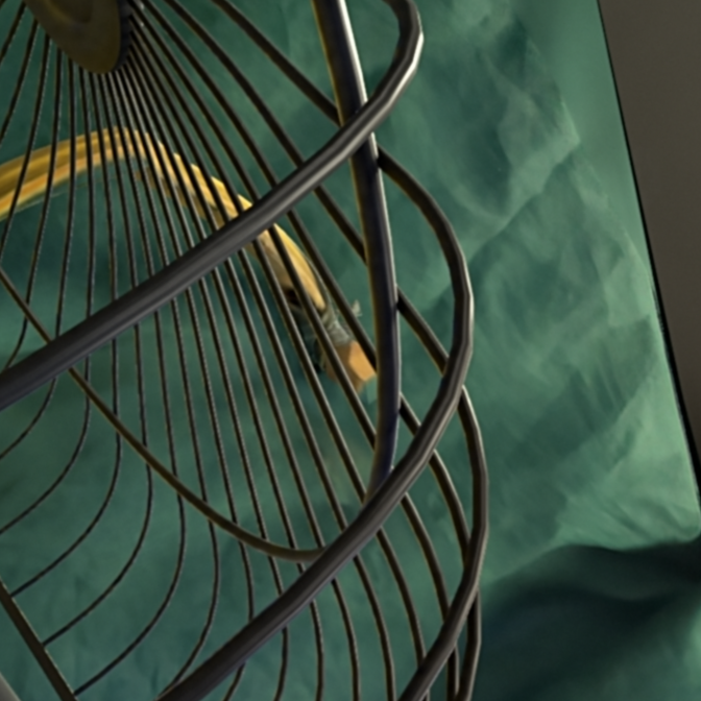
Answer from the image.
Range to the point at column 565, row 99?
(A) 1965 mm
(B) 987 mm
(C) 496 mm
(C)
Range to the point at column 188, row 603?
(A) 949 mm
(B) 433 mm
(B)
Range to the point at column 618, row 254?
(A) 528 mm
(B) 871 mm
(A)
